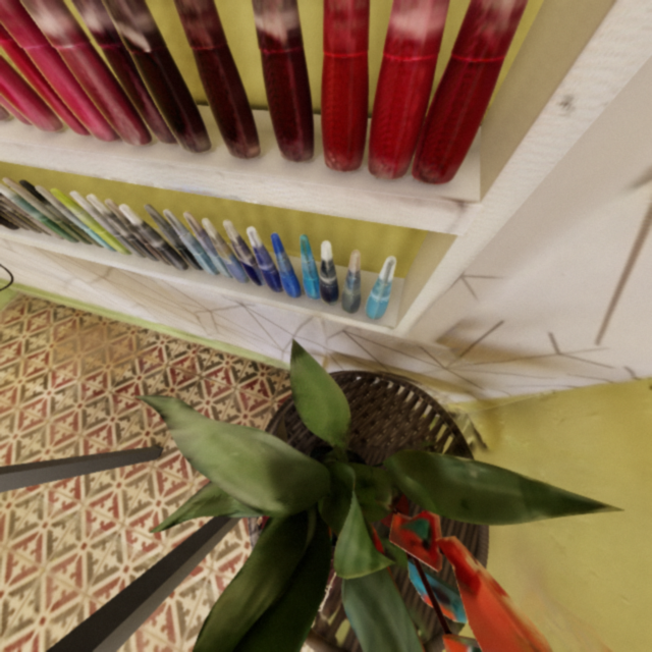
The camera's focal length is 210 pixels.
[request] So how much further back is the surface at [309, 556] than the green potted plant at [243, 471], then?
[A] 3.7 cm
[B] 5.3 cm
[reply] [B] 5.3 cm
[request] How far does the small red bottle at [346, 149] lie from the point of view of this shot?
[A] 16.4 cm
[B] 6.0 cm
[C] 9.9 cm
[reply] [C] 9.9 cm
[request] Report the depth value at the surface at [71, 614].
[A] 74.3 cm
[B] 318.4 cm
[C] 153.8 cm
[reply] [A] 74.3 cm
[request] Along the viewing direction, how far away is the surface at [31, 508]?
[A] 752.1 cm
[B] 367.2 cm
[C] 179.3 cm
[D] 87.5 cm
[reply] [D] 87.5 cm
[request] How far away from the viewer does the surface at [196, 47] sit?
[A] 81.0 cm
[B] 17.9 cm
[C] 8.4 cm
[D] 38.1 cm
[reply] [C] 8.4 cm
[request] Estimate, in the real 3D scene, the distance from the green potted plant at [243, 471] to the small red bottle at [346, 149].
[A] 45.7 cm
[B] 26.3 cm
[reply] [B] 26.3 cm
